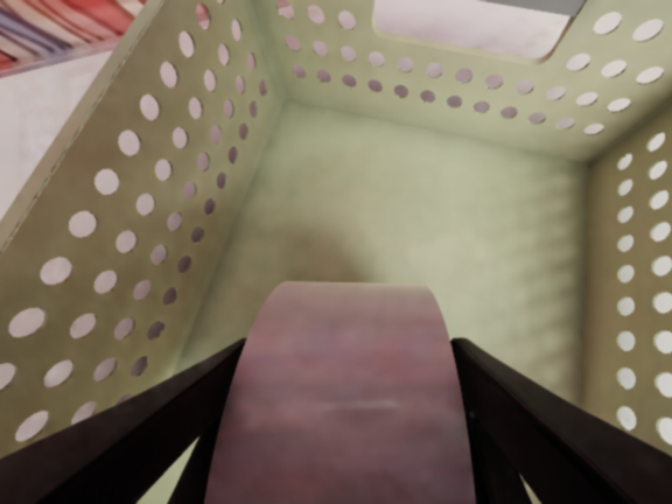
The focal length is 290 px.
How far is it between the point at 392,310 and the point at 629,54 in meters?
0.144

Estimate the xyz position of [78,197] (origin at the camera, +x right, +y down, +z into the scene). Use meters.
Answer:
(-0.073, -0.016, 0.092)

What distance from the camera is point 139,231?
4.47 inches

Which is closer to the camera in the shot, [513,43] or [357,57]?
[357,57]

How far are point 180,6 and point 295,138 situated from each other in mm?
81

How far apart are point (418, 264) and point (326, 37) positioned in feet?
0.397

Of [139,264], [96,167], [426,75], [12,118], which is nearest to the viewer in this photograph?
[96,167]

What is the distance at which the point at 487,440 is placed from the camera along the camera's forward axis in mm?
58

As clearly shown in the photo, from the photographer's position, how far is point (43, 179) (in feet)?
0.278

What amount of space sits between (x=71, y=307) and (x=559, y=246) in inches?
8.17

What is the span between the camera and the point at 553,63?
11.7cm

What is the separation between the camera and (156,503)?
0.134 m

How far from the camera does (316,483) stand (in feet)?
0.161

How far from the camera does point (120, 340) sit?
0.117 metres

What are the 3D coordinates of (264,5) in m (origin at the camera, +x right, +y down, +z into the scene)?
(-0.031, -0.114, 0.138)

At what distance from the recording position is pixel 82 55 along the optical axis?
238mm

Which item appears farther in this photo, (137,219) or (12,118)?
(12,118)

